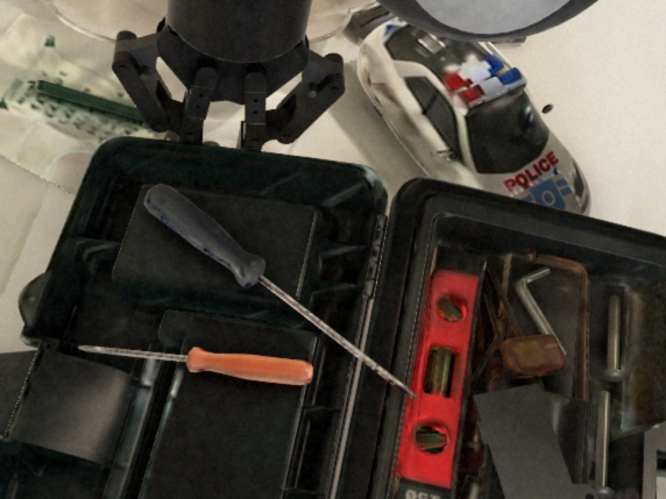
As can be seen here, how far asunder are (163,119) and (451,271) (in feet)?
0.617

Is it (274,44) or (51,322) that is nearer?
(274,44)

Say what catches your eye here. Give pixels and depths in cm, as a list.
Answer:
- red spirit level (441,421): 43.8 cm
- silver bolt (606,410): 46.6 cm
- green pen (66,92): 58.9 cm
- grey blue screwdriver (164,205): 47.8 cm

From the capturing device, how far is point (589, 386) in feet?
1.567

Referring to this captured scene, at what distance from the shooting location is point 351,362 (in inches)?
17.52

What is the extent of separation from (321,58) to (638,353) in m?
0.234

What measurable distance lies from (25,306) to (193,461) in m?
0.125

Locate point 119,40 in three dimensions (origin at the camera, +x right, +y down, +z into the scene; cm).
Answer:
(-11.8, -11.6, 49.2)

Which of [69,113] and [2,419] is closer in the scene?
[2,419]

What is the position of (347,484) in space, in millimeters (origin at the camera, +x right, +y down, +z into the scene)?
(7, 109, 416)

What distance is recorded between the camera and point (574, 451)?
40.7 cm

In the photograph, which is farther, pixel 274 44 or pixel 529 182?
pixel 529 182

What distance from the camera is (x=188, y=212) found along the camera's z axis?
474mm

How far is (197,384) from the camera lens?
454mm

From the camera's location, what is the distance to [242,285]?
1.512 feet

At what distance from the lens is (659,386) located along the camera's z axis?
0.460m

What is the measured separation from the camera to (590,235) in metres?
0.488

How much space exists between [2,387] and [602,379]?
31.6 centimetres
